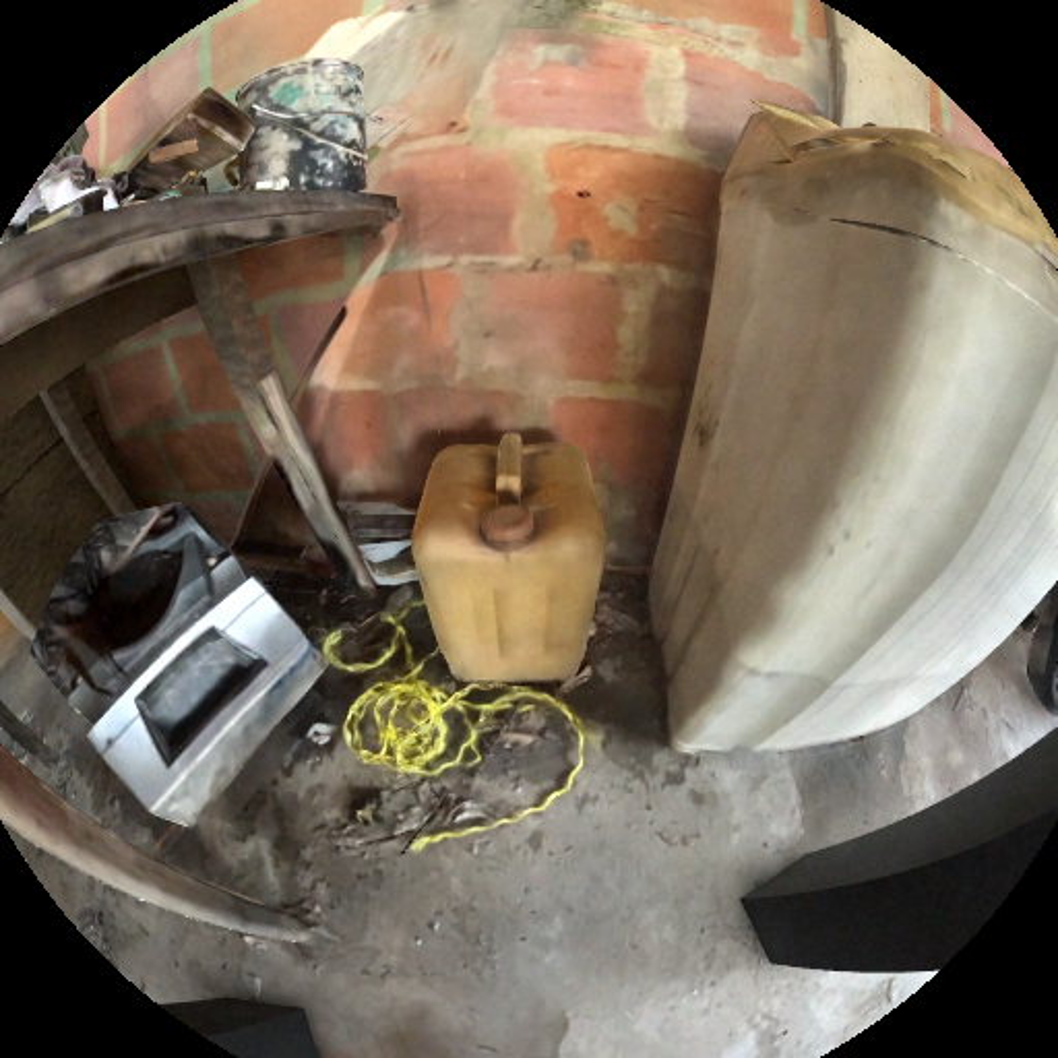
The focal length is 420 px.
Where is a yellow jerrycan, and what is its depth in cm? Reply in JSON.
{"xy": [546, 608], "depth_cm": 54.1}
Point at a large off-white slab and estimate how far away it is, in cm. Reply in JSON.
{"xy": [798, 616], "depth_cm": 31.7}
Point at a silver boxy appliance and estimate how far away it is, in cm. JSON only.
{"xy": [172, 602], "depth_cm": 30.8}
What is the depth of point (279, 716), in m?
0.36
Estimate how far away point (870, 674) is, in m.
0.33
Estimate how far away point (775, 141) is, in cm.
23.5
